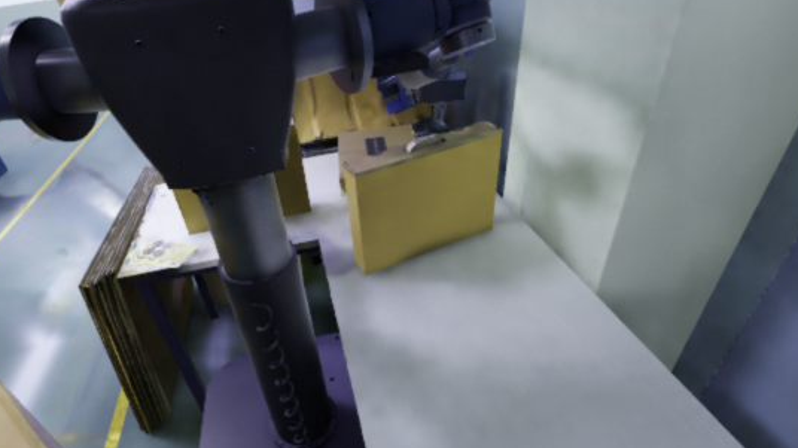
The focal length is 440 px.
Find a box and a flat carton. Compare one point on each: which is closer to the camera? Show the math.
Box: at (454, 206), depth ≈ 117.3 cm
Flat carton: at (94, 298), depth ≈ 129.6 cm
Compare the depths: 117.3 < 129.6
Closer: box
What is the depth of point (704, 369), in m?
1.193
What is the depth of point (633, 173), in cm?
86.1
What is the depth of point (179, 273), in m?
1.328
